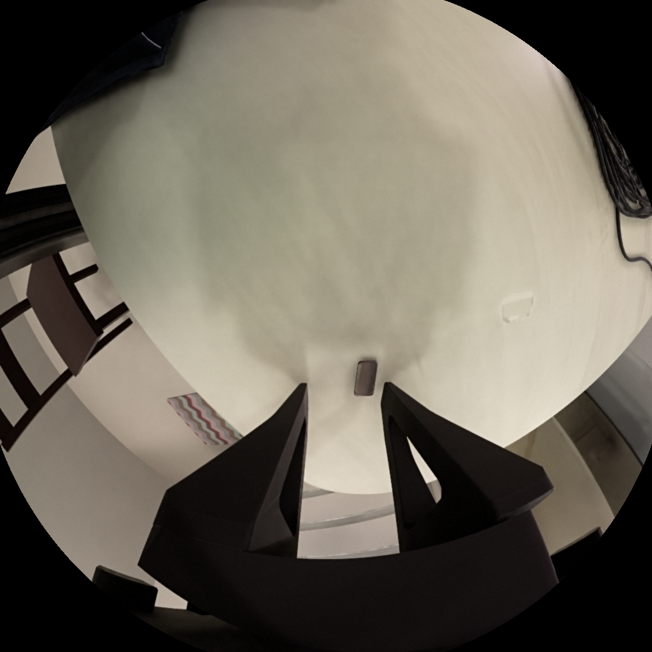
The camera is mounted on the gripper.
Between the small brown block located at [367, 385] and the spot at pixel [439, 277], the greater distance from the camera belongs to the small brown block located at [367, 385].
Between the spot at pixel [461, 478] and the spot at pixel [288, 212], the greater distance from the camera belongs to the spot at pixel [288, 212].
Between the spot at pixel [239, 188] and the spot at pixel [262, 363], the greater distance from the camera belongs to the spot at pixel [262, 363].
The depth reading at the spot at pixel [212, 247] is 80 mm.
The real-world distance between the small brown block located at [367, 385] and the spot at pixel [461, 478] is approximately 70 mm.
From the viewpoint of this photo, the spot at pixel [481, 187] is 67 mm away.
